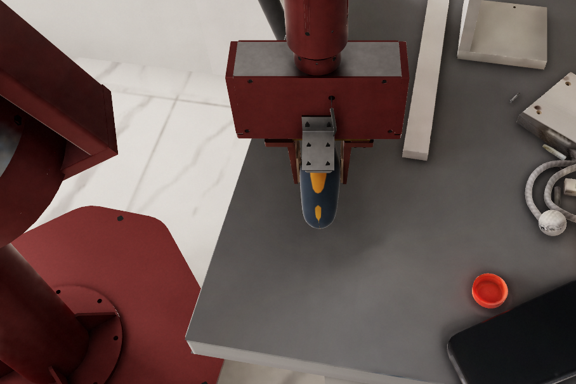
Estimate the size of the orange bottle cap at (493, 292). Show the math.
Actual span ≈ 3.4 cm
Edge pixels: (473, 283), (505, 298)
Span in the image = sqrt((505 - 473)^2 + (298 - 283)^2) = 35 px
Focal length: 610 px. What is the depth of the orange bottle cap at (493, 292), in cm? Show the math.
Depth = focal length * actual span / span in the image = 610 * 3.4 / 35 = 59.3 cm
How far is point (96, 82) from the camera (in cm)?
27.2
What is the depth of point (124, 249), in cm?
124.6
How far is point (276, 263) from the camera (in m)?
0.644
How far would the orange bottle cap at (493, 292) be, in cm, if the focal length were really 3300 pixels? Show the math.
Depth = focal length * actual span / span in the image = 3300 * 3.4 / 35 = 320.6 cm
